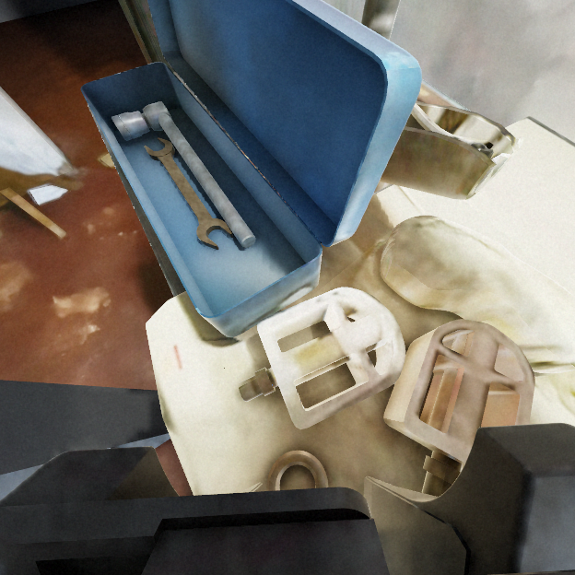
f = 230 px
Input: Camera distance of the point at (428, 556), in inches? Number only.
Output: 2.3
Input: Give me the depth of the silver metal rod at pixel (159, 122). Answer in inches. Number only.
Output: 11.0
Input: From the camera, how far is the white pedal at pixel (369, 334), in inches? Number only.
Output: 5.3
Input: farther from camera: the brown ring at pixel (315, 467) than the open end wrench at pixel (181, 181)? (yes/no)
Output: No.
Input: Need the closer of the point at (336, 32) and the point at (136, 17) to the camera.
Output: point at (336, 32)
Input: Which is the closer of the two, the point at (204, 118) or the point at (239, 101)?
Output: point at (239, 101)
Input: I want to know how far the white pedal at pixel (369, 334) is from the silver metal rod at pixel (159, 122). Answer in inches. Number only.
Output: 12.2
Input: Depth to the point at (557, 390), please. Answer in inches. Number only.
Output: 5.6
